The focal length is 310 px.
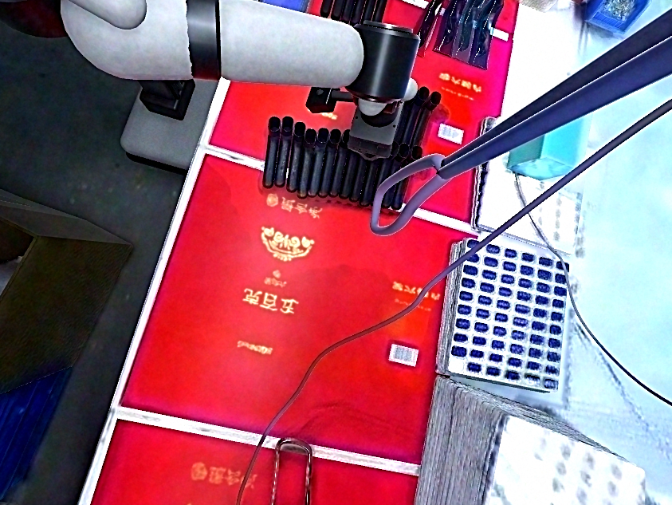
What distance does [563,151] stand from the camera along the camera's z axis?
63.5cm

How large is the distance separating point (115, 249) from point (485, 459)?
1.24 m

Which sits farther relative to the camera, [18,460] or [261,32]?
[18,460]

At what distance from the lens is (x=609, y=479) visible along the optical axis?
0.52m

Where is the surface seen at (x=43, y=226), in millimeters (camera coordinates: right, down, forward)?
(-813, -75, 842)

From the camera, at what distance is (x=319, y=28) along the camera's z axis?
248 mm

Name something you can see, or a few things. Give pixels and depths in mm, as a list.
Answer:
- grid tray (492,296): 653 mm

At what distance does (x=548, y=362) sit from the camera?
66.6 cm

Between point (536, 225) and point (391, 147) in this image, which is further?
point (536, 225)

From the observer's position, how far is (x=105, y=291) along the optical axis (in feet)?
3.84

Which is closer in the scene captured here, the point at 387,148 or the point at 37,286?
the point at 387,148

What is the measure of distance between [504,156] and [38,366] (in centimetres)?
145.3

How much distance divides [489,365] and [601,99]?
2.158 ft

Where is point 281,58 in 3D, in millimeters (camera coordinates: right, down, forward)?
(-45, -160, 246)

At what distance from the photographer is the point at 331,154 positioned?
64.2 centimetres

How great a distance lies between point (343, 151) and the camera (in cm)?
64.4

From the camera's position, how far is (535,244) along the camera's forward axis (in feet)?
2.37

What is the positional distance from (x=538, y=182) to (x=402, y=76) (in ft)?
1.94
